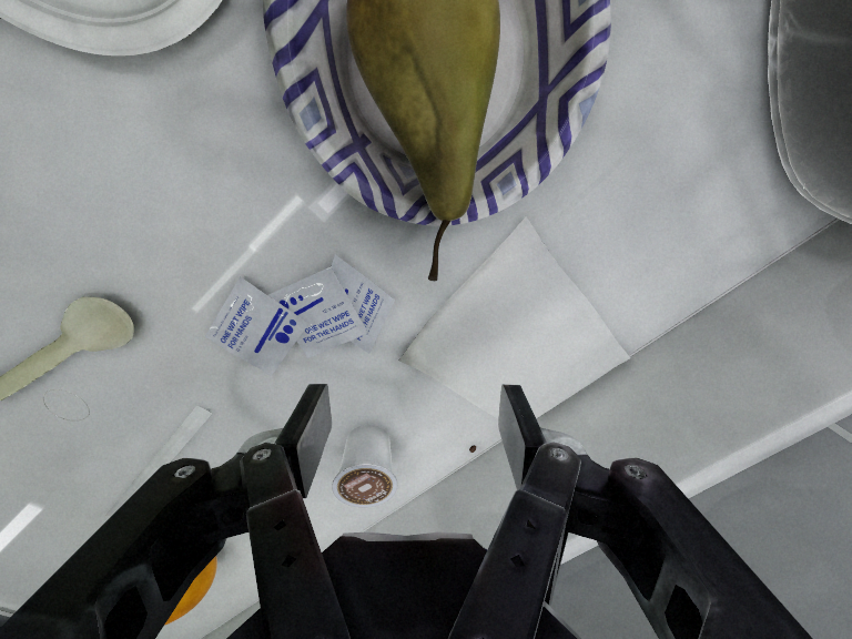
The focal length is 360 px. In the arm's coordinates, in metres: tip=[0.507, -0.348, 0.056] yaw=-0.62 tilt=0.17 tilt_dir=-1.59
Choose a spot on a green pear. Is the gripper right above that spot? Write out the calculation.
Green pear: pixel (392, 49)
Where the gripper would land: (404, 291)
Error right in the image ≈ -0.004 m
Error up in the image ≈ 0.128 m
Image right, in the arm's axes = (cos(yaw), sin(yaw)) = (cos(-0.62), sin(-0.62)) = (0.814, -0.581)
Image up, in the arm's axes = (-sin(yaw), cos(yaw)) = (0.581, 0.814)
Move = error right × image right + error up × image up = -0.004 × (0.814, -0.581) + 0.128 × (0.581, 0.814) = (0.071, 0.107) m
New position = tip + move = (0.507, -0.348) + (0.071, 0.107) = (0.578, -0.241) m
Distance to move = √(0.071² + 0.107²) = 0.128 m
Lined up (within 0.02 m)? 0.128 ≥ 0.02, so no
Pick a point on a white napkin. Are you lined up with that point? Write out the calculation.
White napkin: pixel (501, 325)
Where the gripper would land: (404, 291)
Error right in the image ≈ 0.073 m
Error up in the image ≈ -0.030 m
Image right, in the arm's axes = (cos(yaw), sin(yaw)) = (cos(-0.62), sin(-0.62)) = (0.814, -0.581)
Image up, in the arm's axes = (-sin(yaw), cos(yaw)) = (0.581, 0.814)
Move = error right × image right + error up × image up = 0.073 × (0.814, -0.581) + (-0.030) × (0.581, 0.814) = (0.042, -0.067) m
New position = tip + move = (0.507, -0.348) + (0.042, -0.067) = (0.549, -0.415) m
Distance to move = √(0.042² + (-0.067)²) = 0.079 m
Lined up (within 0.02 m)? 0.079 ≥ 0.02, so no
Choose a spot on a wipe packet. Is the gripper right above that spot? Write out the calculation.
Wipe packet: pixel (330, 316)
Where the gripper would land: (404, 291)
Error right in the image ≈ -0.053 m
Error up in the image ≈ -0.016 m
Image right, in the arm's axes = (cos(yaw), sin(yaw)) = (cos(-0.62), sin(-0.62)) = (0.814, -0.581)
Image up, in the arm's axes = (-sin(yaw), cos(yaw)) = (0.581, 0.814)
Move = error right × image right + error up × image up = -0.053 × (0.814, -0.581) + (-0.016) × (0.581, 0.814) = (-0.052, 0.018) m
New position = tip + move = (0.507, -0.348) + (-0.052, 0.018) = (0.455, -0.330) m
Distance to move = √((-0.052)² + 0.018²) = 0.055 m
Lined up (within 0.02 m)? 0.055 ≥ 0.02, so no
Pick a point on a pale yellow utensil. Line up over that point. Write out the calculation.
Pale yellow utensil: pixel (113, 323)
Where the gripper would land: (404, 291)
Error right in the image ≈ -0.195 m
Error up in the image ≈ -0.015 m
Image right, in the arm's axes = (cos(yaw), sin(yaw)) = (cos(-0.62), sin(-0.62)) = (0.814, -0.581)
Image up, in the arm's axes = (-sin(yaw), cos(yaw)) = (0.581, 0.814)
Move = error right × image right + error up × image up = -0.195 × (0.814, -0.581) + (-0.015) × (0.581, 0.814) = (-0.167, 0.101) m
New position = tip + move = (0.507, -0.348) + (-0.167, 0.101) = (0.340, -0.247) m
Distance to move = √((-0.167)² + 0.101²) = 0.195 m
Already lined up (within 0.02 m)? 0.195 ≥ 0.02, so no
